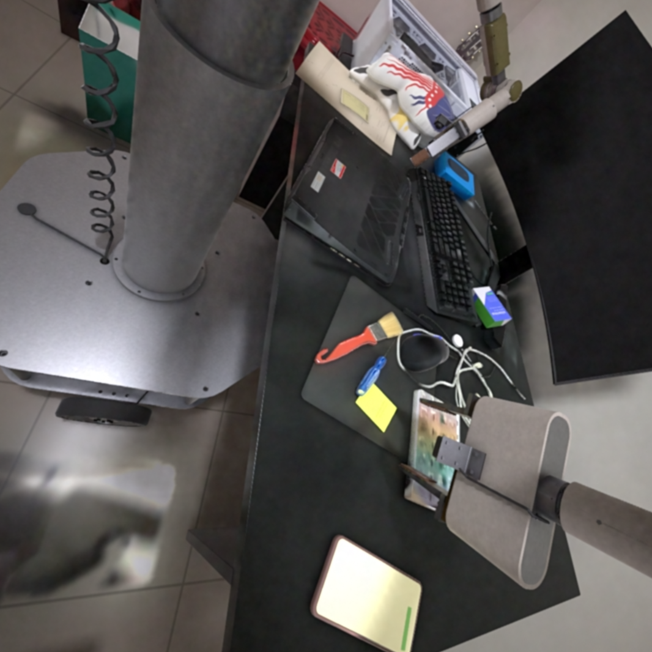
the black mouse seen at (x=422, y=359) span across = 2.6 in
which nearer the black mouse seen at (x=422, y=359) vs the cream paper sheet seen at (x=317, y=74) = the black mouse
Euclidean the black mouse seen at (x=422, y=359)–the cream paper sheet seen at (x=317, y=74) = 28.7 in
